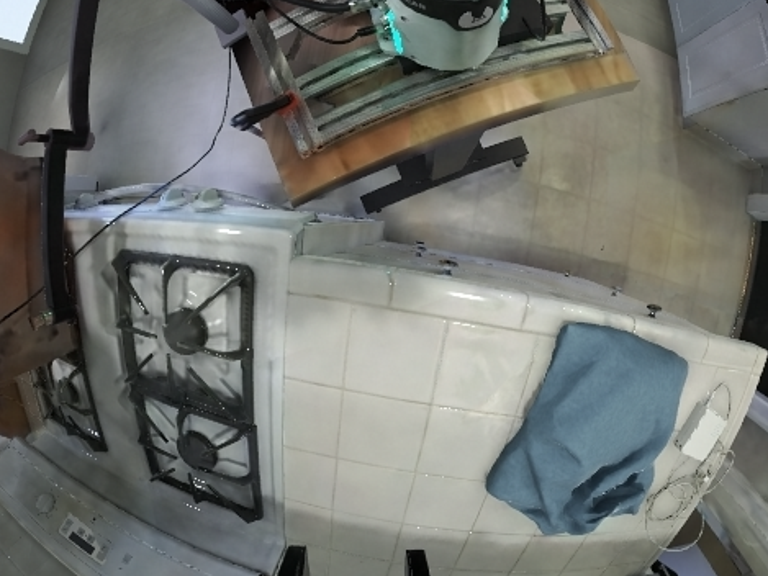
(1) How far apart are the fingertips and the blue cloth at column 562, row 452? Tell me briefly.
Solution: 33.1 cm away.
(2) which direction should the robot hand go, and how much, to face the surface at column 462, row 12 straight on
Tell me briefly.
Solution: 9.1 cm to the right and 38.4 cm up.
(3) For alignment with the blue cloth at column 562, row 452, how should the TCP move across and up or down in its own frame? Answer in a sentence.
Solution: The gripper should go 22.6 cm to the right and 6.9 cm down.
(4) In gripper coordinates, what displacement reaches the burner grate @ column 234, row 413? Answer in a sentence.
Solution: Move the gripper 19.2 cm to the left, 5.2 cm down and 34.3 cm forward.
